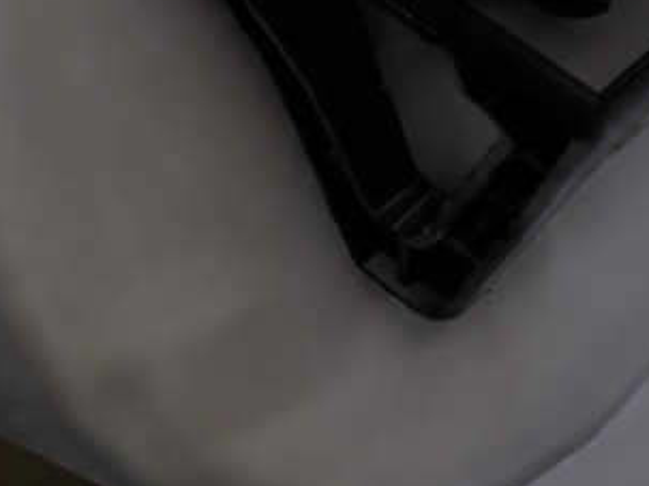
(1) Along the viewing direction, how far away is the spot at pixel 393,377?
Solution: 49.9 centimetres
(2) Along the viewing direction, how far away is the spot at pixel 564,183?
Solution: 42.9 centimetres
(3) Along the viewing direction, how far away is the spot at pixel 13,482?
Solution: 100.0 centimetres
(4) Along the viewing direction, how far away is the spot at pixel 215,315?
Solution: 48.0 centimetres
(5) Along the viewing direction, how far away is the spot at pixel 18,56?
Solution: 45.5 centimetres
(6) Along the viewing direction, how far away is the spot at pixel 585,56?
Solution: 41.2 centimetres
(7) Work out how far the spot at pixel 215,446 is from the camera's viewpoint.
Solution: 48.7 centimetres
